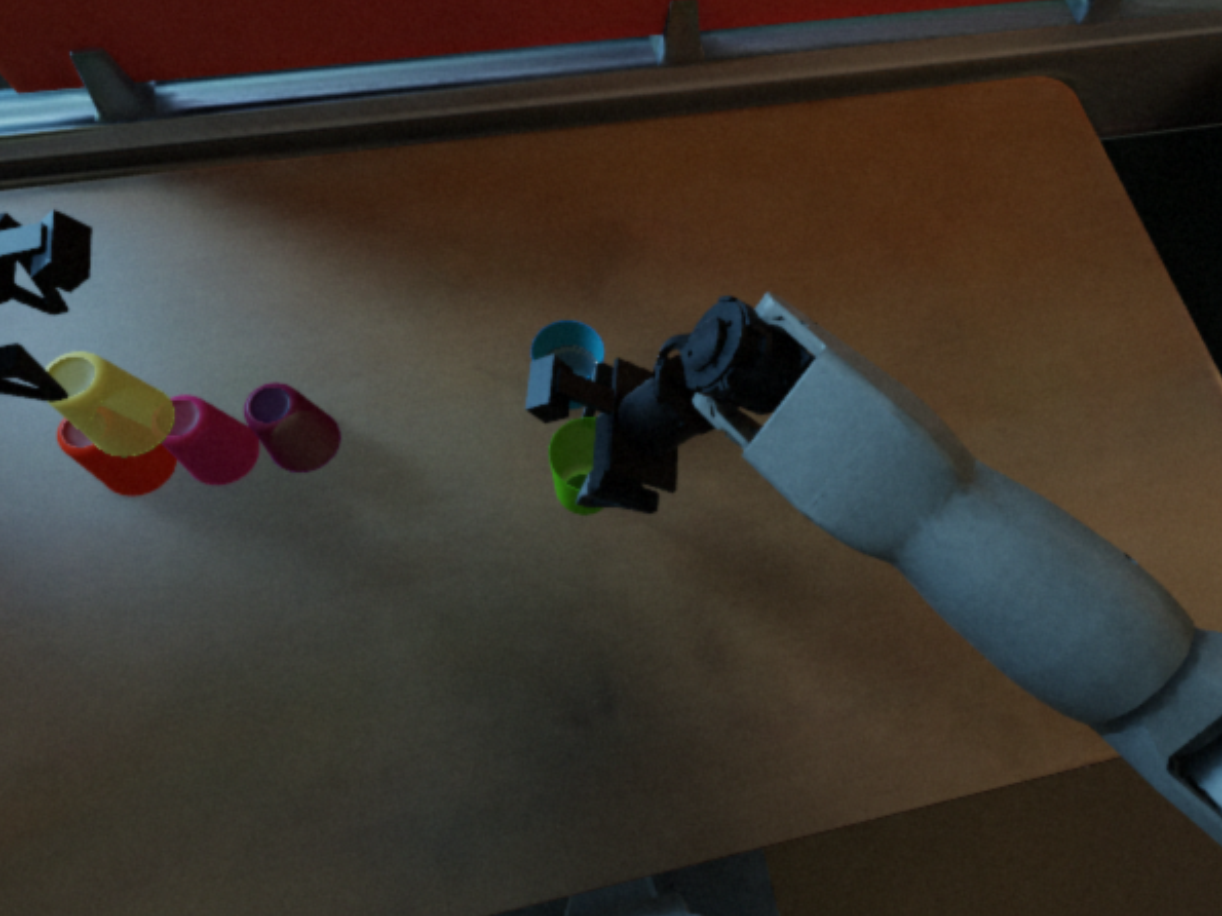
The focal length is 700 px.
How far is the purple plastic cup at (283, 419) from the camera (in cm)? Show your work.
Actual size ~ 10.2 cm
Endpoints: (253, 390), (326, 462)
Size in pixels = sqrt((326 - 253)**2 + (462 - 390)**2) = 103 px
Depth = focal length * actual size / size in pixels = 700 * 10.2 / 103 = 69.3 cm
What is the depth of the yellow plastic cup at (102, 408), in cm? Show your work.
Actual size ~ 7.1 cm
Endpoints: (87, 437), (125, 369)
Size in pixels = sqrt((125 - 87)**2 + (437 - 369)**2) = 78 px
Depth = focal length * actual size / size in pixels = 700 * 7.1 / 78 = 63.7 cm
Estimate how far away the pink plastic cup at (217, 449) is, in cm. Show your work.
Actual size ~ 8.7 cm
Endpoints: (174, 424), (250, 469)
Size in pixels = sqrt((250 - 174)**2 + (469 - 424)**2) = 88 px
Depth = focal length * actual size / size in pixels = 700 * 8.7 / 88 = 69.2 cm
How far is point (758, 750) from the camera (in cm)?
70.7
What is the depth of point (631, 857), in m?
0.669
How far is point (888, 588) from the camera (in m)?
0.771
